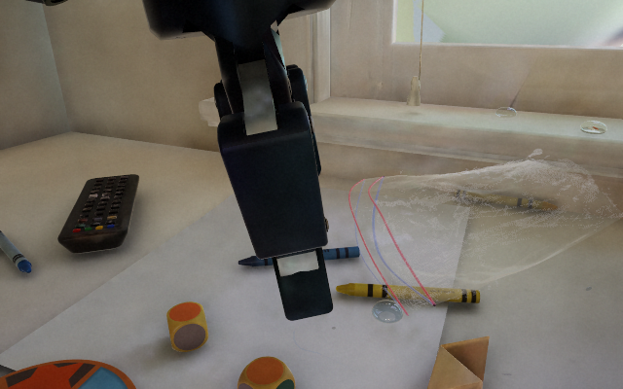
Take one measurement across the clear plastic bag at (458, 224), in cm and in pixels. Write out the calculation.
Actual size ≈ 13.9 cm
Edge pixels: (361, 255), (593, 182)
Size in pixels = √((593 − 361)² + (255 − 182)²) = 243 px
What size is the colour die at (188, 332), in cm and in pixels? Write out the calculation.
Actual size ≈ 2.6 cm
Edge pixels: (183, 302), (192, 351)
Size in pixels = √((192 − 183)² + (351 − 302)²) = 50 px
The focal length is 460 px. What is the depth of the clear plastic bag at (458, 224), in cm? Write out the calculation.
Depth = focal length × actual size ÷ size in pixels = 460 × 13.9 ÷ 243 = 26.3 cm
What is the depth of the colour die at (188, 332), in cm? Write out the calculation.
Depth = focal length × actual size ÷ size in pixels = 460 × 2.6 ÷ 50 = 23.9 cm
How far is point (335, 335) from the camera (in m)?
0.256
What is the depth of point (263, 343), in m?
0.251
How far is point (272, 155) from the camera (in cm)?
13.5
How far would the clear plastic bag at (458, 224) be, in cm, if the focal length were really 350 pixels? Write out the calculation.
Depth = focal length × actual size ÷ size in pixels = 350 × 13.9 ÷ 243 = 20.0 cm
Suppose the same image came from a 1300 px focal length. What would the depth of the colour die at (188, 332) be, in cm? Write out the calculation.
Depth = focal length × actual size ÷ size in pixels = 1300 × 2.6 ÷ 50 = 67.6 cm
